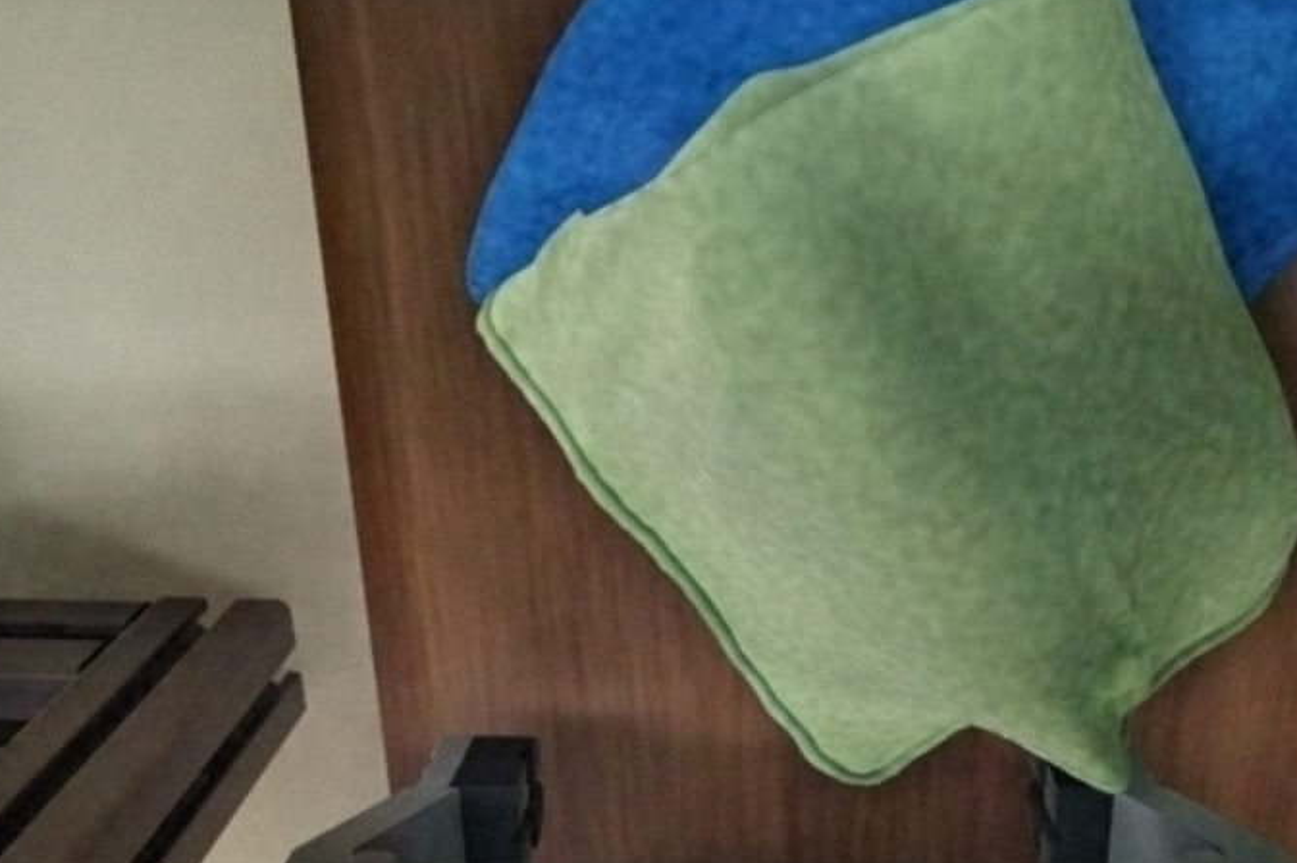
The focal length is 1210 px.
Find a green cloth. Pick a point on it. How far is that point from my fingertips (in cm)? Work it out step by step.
Where the fingertips would meet: at (785, 769), depth ~ 19.4 cm
Green cloth: at (1032, 507), depth ~ 14.0 cm
Forward = object depth - fingertip depth = 14.0 - 19.4 = -5.4 cm
Right of the fingertips ~ 2.8 cm
Down from the fingertips ~ -4.4 cm
Total distance = sqrt(forward**2 + right**2 + down**2) = sqrt((-5.4)**2 + 2.8**2 + (-4.4)**2) = 7.5 cm
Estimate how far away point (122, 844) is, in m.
0.264
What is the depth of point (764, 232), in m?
0.124
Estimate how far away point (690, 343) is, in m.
0.133
